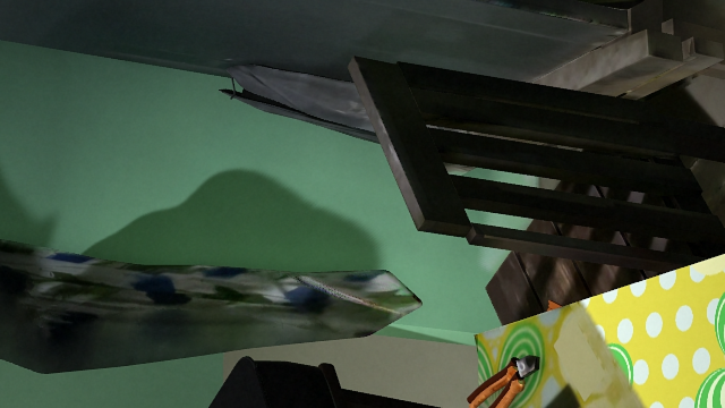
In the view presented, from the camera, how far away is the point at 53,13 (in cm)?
252.7

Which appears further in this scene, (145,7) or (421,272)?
(421,272)

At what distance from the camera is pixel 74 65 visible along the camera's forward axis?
2793 millimetres

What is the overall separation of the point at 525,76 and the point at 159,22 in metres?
0.59

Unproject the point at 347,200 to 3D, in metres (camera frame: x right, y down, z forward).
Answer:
(-0.025, -0.006, 3.007)

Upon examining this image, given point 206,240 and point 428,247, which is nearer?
point 206,240

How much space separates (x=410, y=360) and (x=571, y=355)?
1.52 m

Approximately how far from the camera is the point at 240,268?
2832 millimetres

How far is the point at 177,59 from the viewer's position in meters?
2.71

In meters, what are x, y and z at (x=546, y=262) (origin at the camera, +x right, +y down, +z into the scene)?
(0.261, 0.083, 2.601)

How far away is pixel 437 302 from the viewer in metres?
3.06

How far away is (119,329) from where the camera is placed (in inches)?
105.71

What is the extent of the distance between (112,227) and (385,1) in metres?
0.58

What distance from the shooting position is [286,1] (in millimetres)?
2504

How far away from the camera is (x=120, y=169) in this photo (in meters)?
2.80

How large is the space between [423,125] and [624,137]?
344mm
